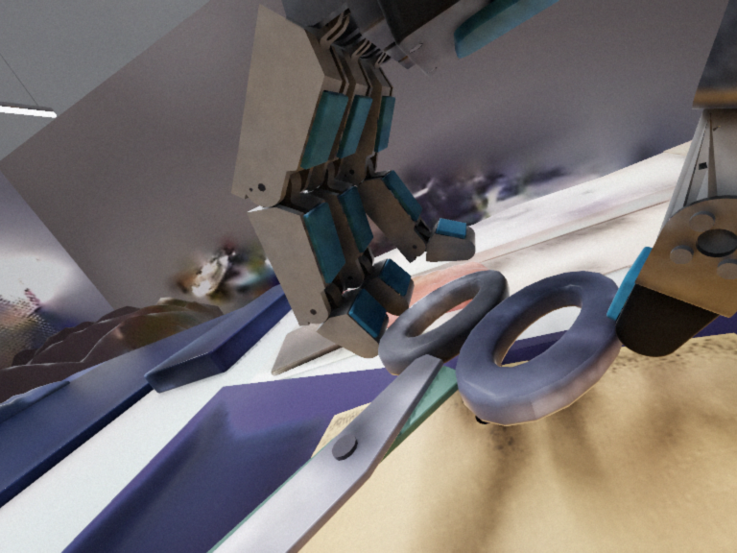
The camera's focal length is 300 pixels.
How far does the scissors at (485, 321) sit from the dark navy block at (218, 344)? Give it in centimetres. 42.9
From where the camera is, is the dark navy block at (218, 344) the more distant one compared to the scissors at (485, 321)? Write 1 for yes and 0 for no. 1
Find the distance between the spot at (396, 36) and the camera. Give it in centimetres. 8.3
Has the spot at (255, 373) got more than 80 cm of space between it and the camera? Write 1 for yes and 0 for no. 0
